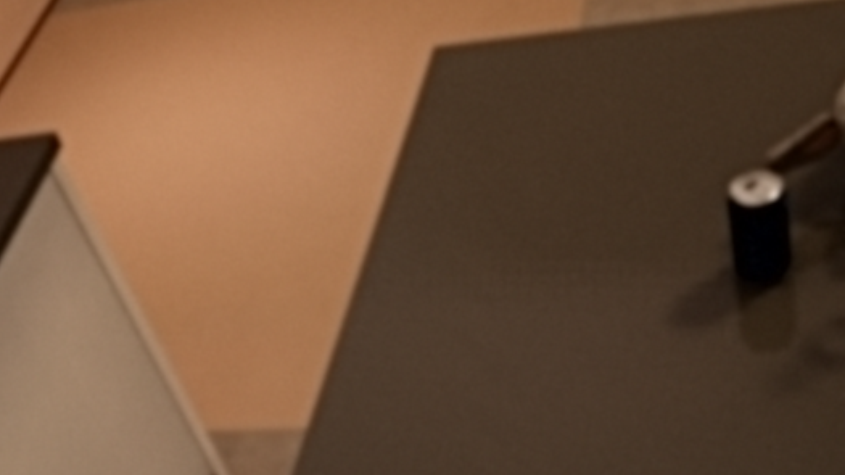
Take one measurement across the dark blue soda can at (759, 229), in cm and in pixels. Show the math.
Physical span ≈ 12.8 cm
Edges: (754, 172), (764, 281)
Span in pixels = √((764 - 754)² + (281 - 172)²) = 109 px
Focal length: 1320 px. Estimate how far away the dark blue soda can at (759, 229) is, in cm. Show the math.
Depth = focal length · physical span / span in pixels = 1320 · 12.8 / 109 = 155.0 cm
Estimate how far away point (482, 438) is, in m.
1.528
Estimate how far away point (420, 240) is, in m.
1.810
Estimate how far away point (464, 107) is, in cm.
199.5
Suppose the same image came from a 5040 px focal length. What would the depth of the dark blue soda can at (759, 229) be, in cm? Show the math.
Depth = focal length · physical span / span in pixels = 5040 · 12.8 / 109 = 591.9 cm
